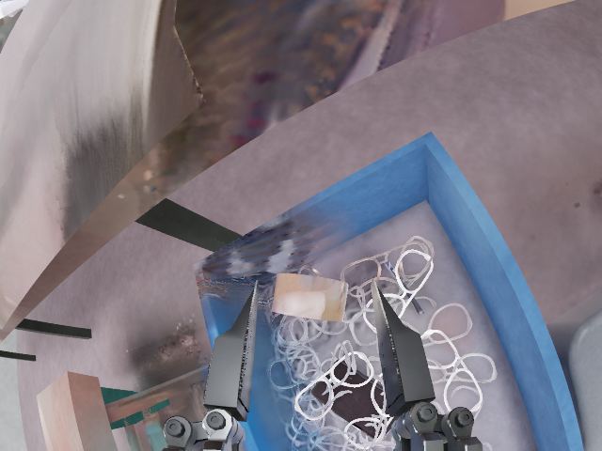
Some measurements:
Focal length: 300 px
lens-to-tape roll at (289, 286) distance ... 37.5 cm
depth to the black phone at (354, 403) ... 37.2 cm
pixel (245, 271) observed depth ... 52.0 cm
pixel (383, 283) depth estimate ... 44.5 cm
closer to viewer pixel (236, 416) vs pixel (482, 416) ... pixel (236, 416)
